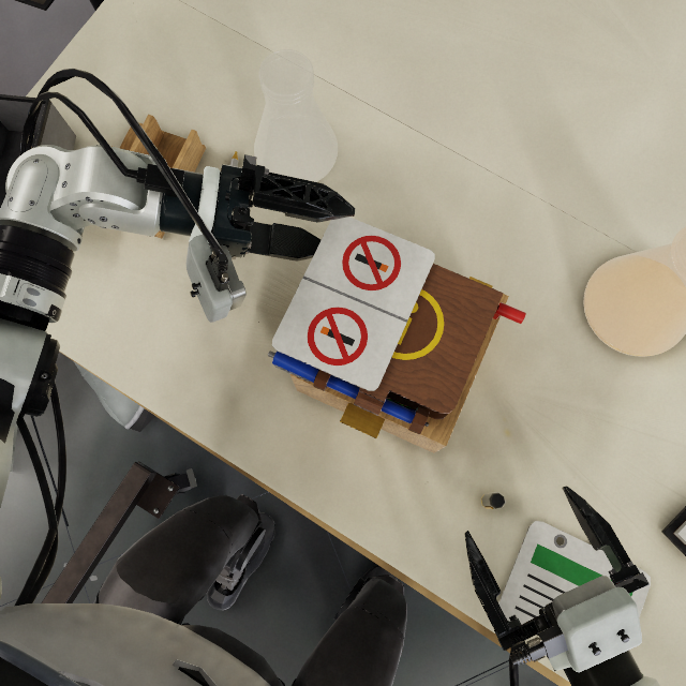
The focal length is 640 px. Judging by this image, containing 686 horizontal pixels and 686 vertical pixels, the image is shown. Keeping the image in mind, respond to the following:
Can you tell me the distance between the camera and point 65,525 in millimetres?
1348

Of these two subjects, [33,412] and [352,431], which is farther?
[352,431]

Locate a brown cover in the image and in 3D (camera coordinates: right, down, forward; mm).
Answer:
(446, 311), at (84, -26, 520)

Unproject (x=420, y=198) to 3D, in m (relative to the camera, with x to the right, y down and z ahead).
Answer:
(0.081, -0.151, 0.673)

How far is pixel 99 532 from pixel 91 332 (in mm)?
717

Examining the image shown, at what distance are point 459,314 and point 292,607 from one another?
3.238 ft

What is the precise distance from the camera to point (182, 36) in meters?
0.72

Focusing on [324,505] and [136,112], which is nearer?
[324,505]

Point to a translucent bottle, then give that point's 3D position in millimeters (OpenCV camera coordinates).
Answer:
[300,127], at (-40, -203, 605)

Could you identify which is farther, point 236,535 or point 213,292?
point 236,535

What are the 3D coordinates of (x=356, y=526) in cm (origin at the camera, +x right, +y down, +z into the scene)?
(1.2, 16.9, 59.3)

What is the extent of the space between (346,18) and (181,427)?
1.601 feet

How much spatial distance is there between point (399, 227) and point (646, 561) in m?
0.39

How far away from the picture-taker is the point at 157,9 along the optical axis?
733mm

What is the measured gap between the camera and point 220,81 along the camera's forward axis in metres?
0.71

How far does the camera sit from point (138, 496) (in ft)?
4.11

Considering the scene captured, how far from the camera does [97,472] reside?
1.38 m

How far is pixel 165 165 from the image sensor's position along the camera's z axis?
0.42m

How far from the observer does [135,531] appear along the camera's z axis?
1345 mm

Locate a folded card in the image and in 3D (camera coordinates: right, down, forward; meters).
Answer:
(351,269), at (0.007, -0.060, 0.526)
